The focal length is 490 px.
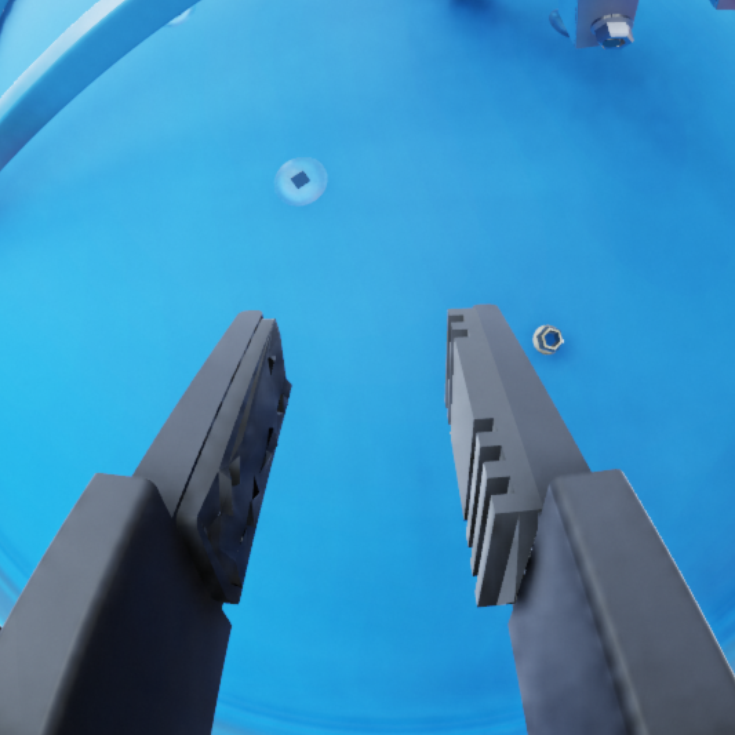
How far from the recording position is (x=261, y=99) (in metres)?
0.163

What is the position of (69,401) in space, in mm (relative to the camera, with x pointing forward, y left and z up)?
(169, 118, -17)

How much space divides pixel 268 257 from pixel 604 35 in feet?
0.409

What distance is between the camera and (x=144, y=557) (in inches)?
1.27

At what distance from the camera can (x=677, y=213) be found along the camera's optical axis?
0.488ft

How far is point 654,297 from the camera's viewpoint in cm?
14.8

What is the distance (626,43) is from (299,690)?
0.247 metres

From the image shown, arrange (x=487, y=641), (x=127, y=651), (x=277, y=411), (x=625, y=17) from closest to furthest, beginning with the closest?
(x=127, y=651)
(x=277, y=411)
(x=625, y=17)
(x=487, y=641)

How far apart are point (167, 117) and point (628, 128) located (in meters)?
0.184

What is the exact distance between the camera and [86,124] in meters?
0.173

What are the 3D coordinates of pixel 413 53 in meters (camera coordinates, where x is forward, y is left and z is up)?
(0.159, -0.016, 0.121)

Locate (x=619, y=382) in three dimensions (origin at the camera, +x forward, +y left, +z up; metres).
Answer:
(0.149, -0.085, -0.007)

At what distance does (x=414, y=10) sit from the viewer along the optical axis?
0.528ft

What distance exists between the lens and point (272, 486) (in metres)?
0.158

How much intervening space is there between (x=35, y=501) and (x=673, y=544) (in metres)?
0.260

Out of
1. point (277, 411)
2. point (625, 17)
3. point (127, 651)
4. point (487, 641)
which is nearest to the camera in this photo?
point (127, 651)

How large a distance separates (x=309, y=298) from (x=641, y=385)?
0.384 ft

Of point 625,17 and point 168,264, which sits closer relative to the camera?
point 625,17

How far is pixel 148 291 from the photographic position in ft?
0.538

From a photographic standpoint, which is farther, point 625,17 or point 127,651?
point 625,17

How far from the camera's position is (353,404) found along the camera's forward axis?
155 millimetres

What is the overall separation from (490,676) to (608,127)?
215 mm

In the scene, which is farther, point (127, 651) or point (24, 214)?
point (24, 214)
